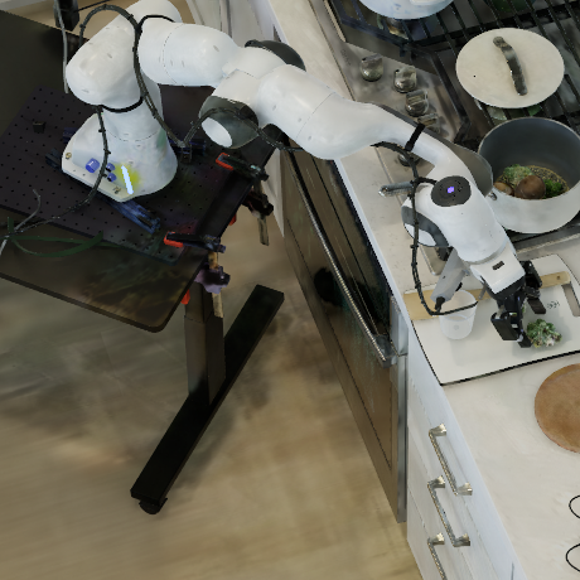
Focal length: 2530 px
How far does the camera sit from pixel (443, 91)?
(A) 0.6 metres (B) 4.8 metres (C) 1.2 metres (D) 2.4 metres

B

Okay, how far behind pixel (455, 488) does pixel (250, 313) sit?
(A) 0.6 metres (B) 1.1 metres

B

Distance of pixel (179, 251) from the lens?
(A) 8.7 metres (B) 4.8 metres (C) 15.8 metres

B

